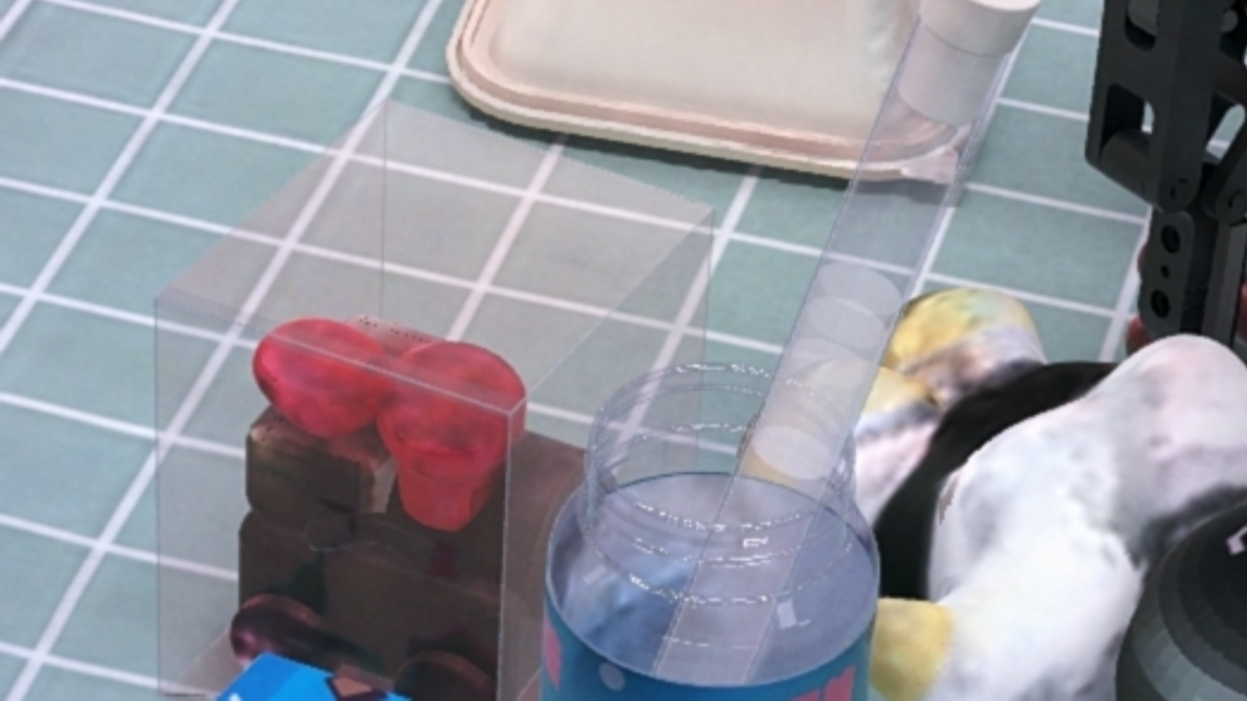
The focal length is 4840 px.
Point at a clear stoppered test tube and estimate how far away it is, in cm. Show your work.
Position in the image: (938, 137)
Opposite edges: (815, 266), (908, 304)
Size in pixels = sqrt((908 - 815)^2 + (304 - 266)^2) = 100 px
Physical size: about 1.9 cm
Distance = focal length * physical size / size in pixels = 4840 * 1.9 / 100 = 92.0 cm
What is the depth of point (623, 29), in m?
1.177
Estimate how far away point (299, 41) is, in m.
1.214
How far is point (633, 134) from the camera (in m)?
1.177
